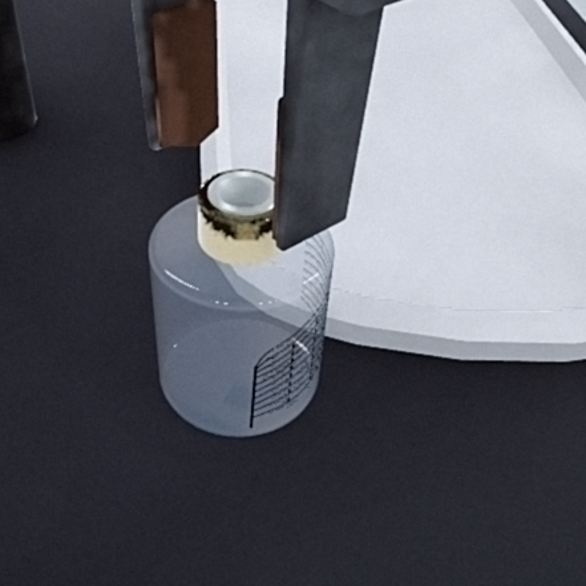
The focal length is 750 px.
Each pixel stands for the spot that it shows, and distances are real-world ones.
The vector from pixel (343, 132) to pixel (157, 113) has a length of 74 millimetres.
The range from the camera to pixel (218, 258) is 257 millimetres.
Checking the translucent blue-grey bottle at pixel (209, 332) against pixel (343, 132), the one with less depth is pixel (343, 132).
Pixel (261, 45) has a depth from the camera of 544 millimetres.
